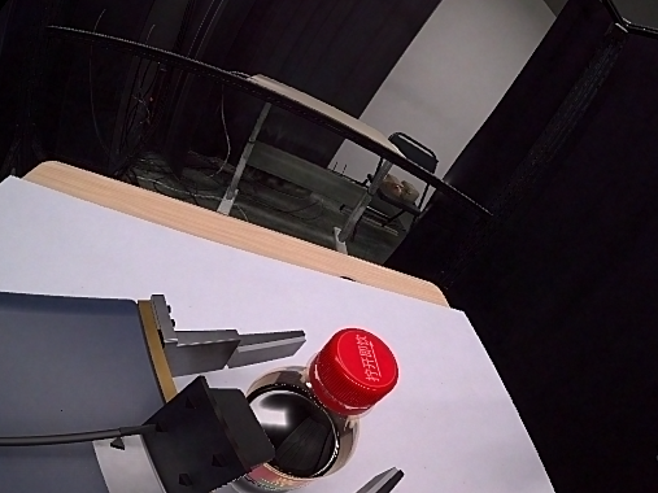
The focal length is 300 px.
**Quick one: the red plastic bottle cap at <360, 379> or point <508, 127>, which is farther out from the camera?**
point <508, 127>

**please estimate depth for point <223, 282>
Use centimetres. Number only.**
32

**What is the range offset of point <583, 60> behind point <252, 271>, in centimetres? Number only.**
50

**Say the depth of point <569, 17>. Use centimetres. Number only.**
76

**Calculate the distance from the red plastic bottle cap at <360, 379> to point <274, 264>. Use centimetres. Number only.**
30

**How far back from the lens is point <274, 264>, in centimetres? Number only.**
38

**Next, the distance between point <583, 60> and point <569, 17>. Use centimetres. Number only.**
22

